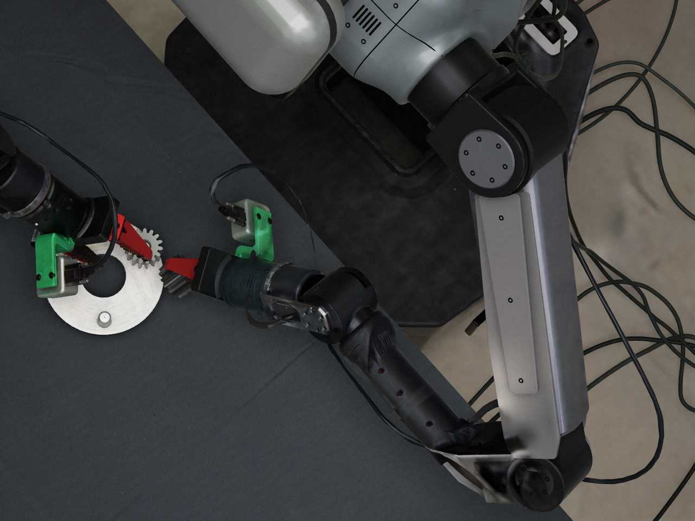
Query: how far away is the surface at x=477, y=299 from the camera in this shot
1. 28.1ft
2. 10.9ft
3. 17.5ft
Result: 2
Query: Distance of the surface at x=273, y=330 from the lens?
1. 5.8ft
2. 8.8ft
3. 2.5ft
4. 3.8ft
Result: 2
Query: Can you tell if the surface at x=31, y=510 is more than 14ft away from the camera?
1. No
2. Yes
Result: 1
Query: Find the real distance, not the image one, between the surface at x=181, y=232 and the surface at x=477, y=299.
1. 2.4ft
2. 7.4ft
3. 4.2ft
Result: 1
Query: So how far away from us is the surface at x=135, y=480 in this picture?
1. 19.5ft
2. 8.6ft
3. 13.0ft
Result: 2
Query: Compare the surface at x=576, y=190 with the surface at x=181, y=232: which one is closer to the camera?
1. the surface at x=181, y=232
2. the surface at x=576, y=190
Result: 1
Query: The surface at x=313, y=274 is how far from the camera?
1. 3.1ft
2. 5.0ft
3. 13.4ft
4. 8.2ft
Result: 4
